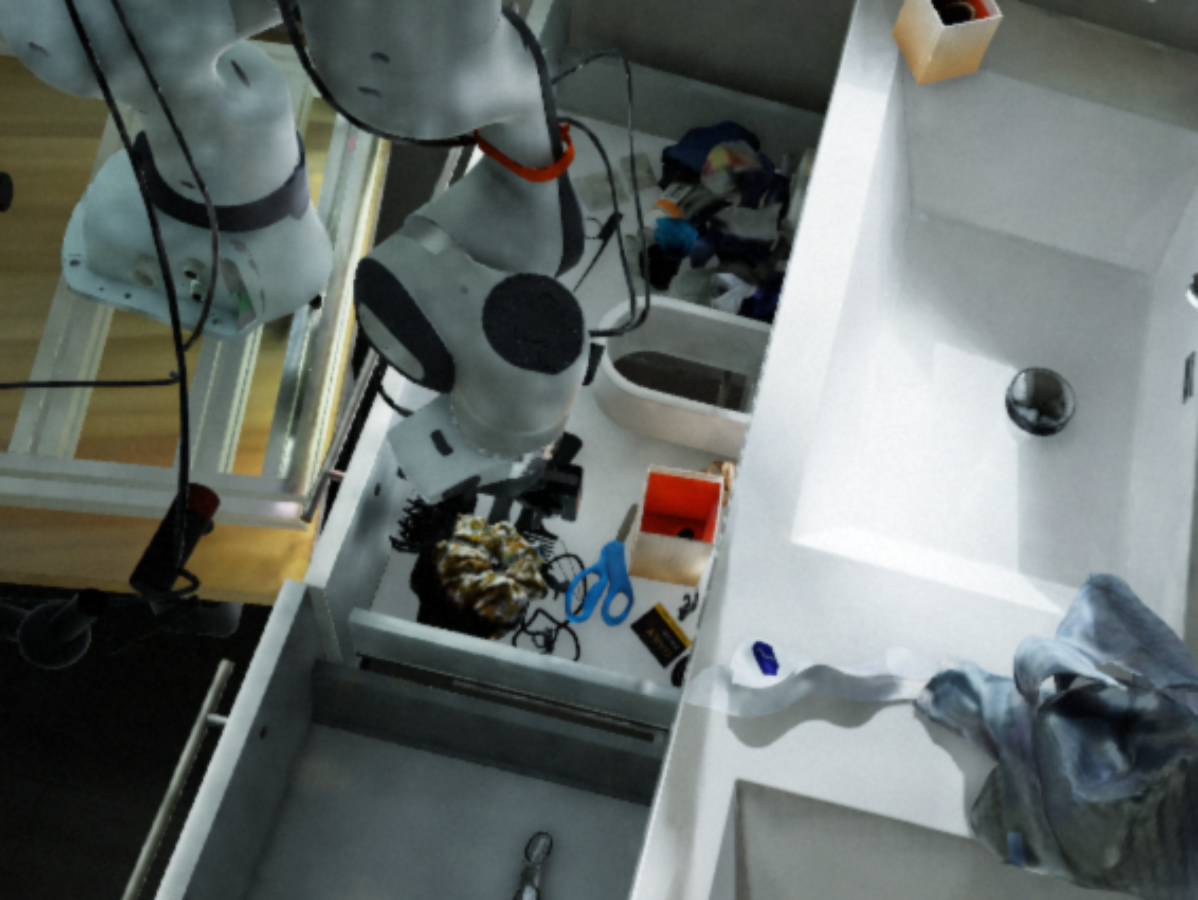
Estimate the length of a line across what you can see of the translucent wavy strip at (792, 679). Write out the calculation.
Physical size ≈ 16.8 cm
Edges: (701, 673), (922, 689)
Apparent size = √((922 - 701)² + (689 - 673)²) = 222 px
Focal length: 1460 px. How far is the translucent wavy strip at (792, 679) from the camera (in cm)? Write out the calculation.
Distance = focal length · physical size / apparent size = 1460 · 16.8 / 222 = 110.5 cm
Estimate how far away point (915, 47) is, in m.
1.382
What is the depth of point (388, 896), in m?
1.223
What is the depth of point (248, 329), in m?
1.264
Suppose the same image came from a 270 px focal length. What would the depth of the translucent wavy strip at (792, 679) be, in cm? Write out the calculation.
Distance = focal length · physical size / apparent size = 270 · 16.8 / 222 = 20.4 cm
